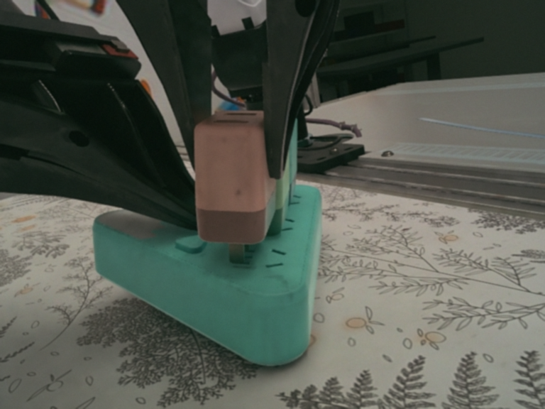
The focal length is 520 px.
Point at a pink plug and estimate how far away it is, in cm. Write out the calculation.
Position in the image: (237, 217)
Edge pixels: (233, 110), (237, 263)
Apparent size = √((237 − 233)² + (263 − 110)²) = 153 px
Real size ≈ 6.3 cm
Depth = focal length × real size ÷ apparent size = 520 × 6.3 ÷ 153 = 21.4 cm
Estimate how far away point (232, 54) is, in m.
0.507
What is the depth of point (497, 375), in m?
0.173
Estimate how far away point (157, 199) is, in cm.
23.4
